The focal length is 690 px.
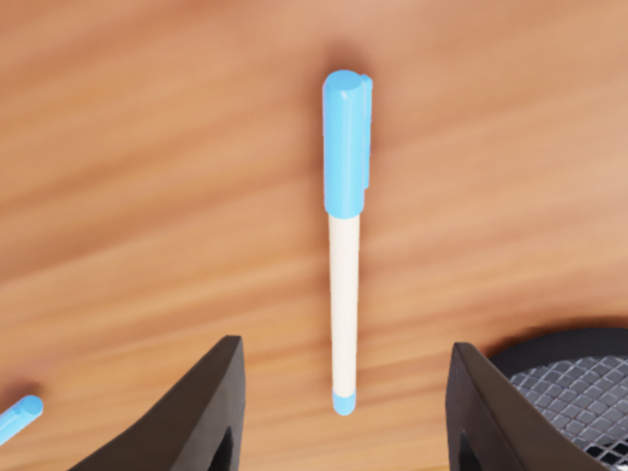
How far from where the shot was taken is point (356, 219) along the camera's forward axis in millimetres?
172

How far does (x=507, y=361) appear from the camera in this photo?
8.58 inches

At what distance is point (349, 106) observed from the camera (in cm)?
14.4

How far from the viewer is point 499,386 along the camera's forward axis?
9.4cm

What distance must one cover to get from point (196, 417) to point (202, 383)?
0.033 ft

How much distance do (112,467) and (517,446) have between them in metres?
0.044

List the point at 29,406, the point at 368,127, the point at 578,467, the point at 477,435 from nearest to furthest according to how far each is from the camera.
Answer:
1. the point at 578,467
2. the point at 477,435
3. the point at 368,127
4. the point at 29,406

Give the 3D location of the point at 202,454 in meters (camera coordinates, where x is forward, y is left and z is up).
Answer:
(0.087, 0.014, -0.027)

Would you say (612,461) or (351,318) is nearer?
(351,318)

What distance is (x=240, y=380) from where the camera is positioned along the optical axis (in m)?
0.113

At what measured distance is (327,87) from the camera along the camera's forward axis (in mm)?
144

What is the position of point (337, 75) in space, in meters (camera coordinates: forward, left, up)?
(0.146, -0.005, 0.034)

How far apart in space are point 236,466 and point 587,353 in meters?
0.133

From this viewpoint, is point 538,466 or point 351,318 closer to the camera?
point 538,466

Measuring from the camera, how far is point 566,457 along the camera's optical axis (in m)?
0.075

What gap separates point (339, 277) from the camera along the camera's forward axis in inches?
7.37

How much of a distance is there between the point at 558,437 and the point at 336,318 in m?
0.124
